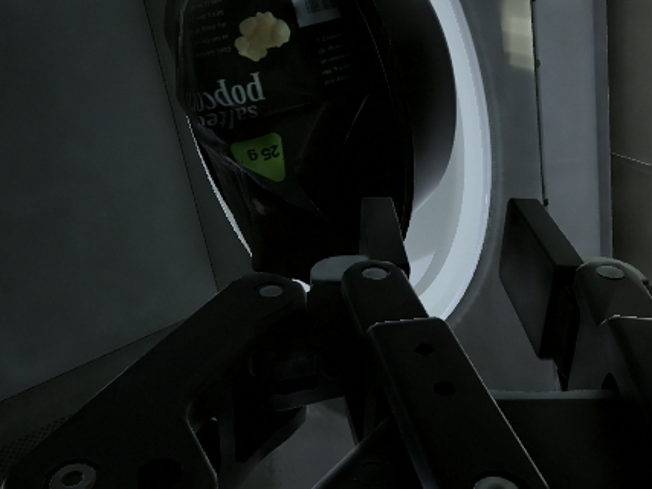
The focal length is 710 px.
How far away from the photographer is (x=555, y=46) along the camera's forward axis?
0.836ft

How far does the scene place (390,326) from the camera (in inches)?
4.02

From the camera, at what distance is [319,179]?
28.7cm

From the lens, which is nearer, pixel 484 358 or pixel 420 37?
pixel 420 37

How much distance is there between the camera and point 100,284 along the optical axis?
0.527 m

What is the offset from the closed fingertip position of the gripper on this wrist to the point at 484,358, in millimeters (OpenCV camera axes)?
(46, 56, 163)

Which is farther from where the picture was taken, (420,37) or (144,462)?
(420,37)

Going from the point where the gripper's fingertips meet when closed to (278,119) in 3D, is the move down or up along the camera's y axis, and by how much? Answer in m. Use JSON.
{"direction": "up", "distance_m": 0.046}

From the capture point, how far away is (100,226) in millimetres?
518

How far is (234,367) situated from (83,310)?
1.481ft

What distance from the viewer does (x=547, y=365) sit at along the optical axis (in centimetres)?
30.1

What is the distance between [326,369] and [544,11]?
17.8 centimetres

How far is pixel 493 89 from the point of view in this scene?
0.895 ft

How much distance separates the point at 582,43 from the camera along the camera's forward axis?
264 mm

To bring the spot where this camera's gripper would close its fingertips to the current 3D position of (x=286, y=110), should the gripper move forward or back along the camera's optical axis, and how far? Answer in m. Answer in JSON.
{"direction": "forward", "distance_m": 0.096}

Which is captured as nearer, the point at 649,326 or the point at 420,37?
the point at 649,326

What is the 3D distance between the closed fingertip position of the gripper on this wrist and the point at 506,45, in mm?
120

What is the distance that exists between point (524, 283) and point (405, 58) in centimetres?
12.9

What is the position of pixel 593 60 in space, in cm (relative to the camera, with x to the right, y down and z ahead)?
(10.3, -7.1, 27.0)

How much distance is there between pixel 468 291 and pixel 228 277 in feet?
0.877

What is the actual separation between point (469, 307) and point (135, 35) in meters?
0.321

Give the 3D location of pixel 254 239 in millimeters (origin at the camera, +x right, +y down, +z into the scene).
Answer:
(-33, -2, 328)

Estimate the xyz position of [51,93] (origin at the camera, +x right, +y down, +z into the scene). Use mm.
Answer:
(-185, -101, 480)

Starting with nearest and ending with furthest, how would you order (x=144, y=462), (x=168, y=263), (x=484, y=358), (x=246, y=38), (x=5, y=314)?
(x=144, y=462) → (x=246, y=38) → (x=484, y=358) → (x=5, y=314) → (x=168, y=263)

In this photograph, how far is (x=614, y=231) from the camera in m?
0.313

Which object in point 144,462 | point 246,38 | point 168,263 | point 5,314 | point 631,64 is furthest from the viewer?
point 168,263

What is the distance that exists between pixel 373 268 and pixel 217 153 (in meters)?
0.180
